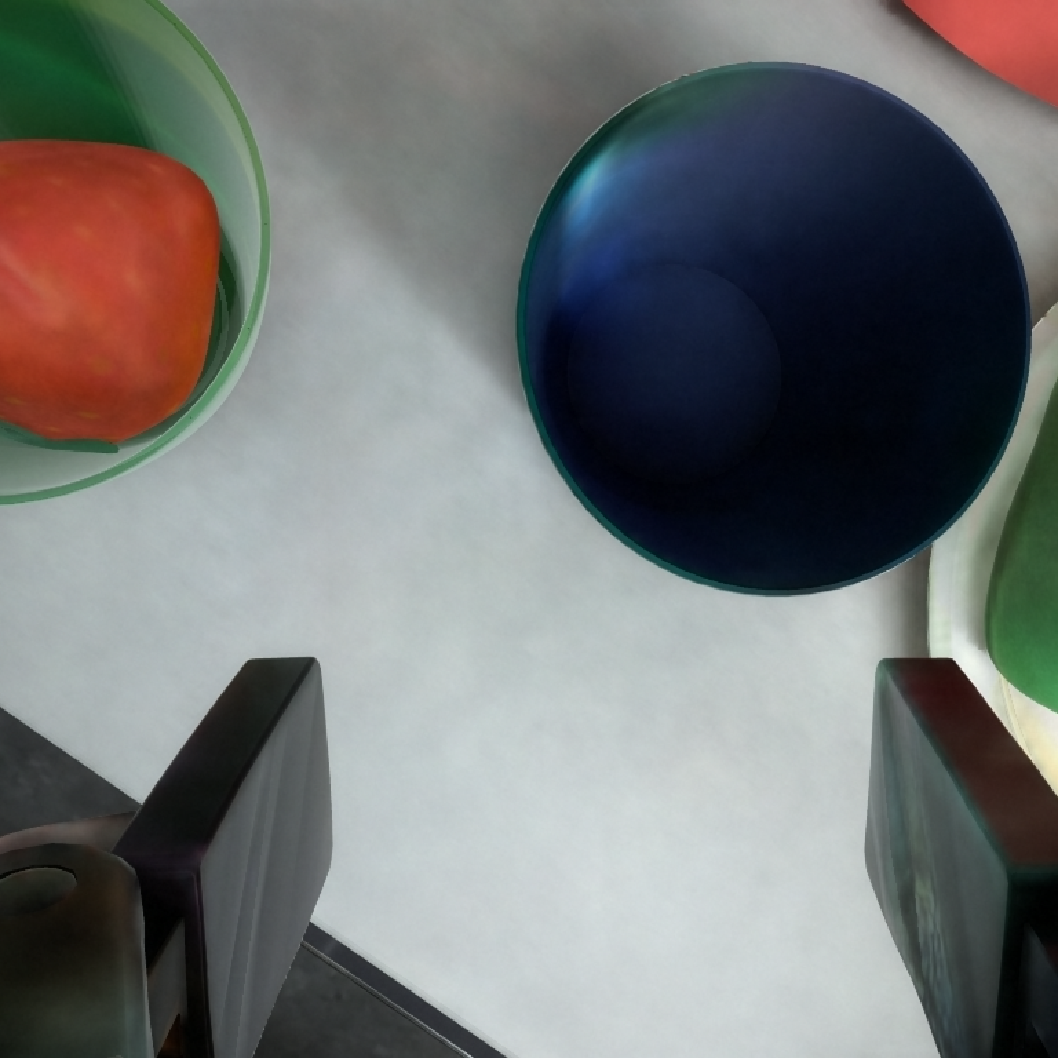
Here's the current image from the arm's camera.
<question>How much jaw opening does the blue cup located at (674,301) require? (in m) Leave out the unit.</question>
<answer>0.079</answer>
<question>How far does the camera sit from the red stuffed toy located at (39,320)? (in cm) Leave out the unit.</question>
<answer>18.5</answer>
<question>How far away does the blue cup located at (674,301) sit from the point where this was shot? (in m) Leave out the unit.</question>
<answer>0.253</answer>
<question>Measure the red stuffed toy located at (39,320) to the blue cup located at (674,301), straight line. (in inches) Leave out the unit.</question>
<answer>4.7</answer>
